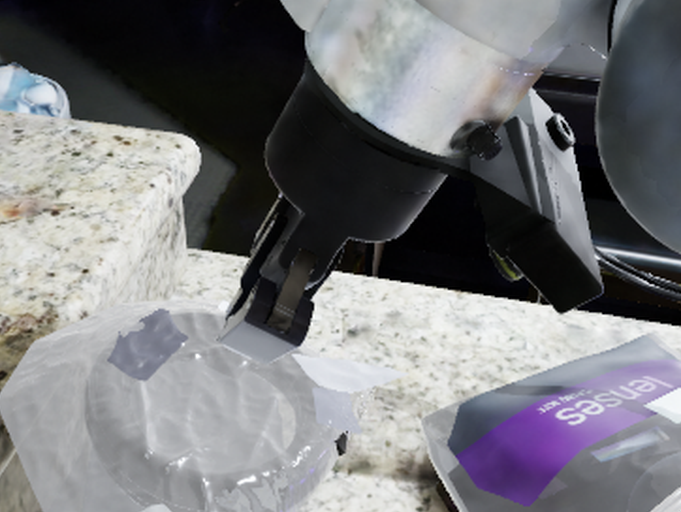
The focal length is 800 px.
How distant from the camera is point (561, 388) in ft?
1.716

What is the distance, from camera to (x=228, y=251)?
6.971 ft

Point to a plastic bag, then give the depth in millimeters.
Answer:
[236, 458], 354 millimeters

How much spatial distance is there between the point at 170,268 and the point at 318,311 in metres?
0.125

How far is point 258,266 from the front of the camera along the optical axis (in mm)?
376

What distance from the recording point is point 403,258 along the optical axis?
198.1cm

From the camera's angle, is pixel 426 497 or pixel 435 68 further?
pixel 426 497

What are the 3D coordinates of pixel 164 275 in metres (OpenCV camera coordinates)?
(-0.140, 0.016, 0.635)

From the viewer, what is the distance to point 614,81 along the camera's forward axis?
21.1 centimetres

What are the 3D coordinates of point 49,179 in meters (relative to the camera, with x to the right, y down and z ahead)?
(-0.210, -0.055, 0.577)

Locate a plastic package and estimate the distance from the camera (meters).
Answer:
(657, 435), 0.460 meters

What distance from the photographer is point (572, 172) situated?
37.9 centimetres

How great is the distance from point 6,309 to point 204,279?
0.228 metres

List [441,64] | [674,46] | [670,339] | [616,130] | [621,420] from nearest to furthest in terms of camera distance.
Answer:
[674,46] → [616,130] → [441,64] → [621,420] → [670,339]

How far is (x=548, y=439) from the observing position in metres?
0.472

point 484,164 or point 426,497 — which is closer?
point 484,164

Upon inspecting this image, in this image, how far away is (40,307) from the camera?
1.530ft

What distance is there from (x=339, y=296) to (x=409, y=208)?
33.5cm

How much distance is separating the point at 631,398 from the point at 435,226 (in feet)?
4.859
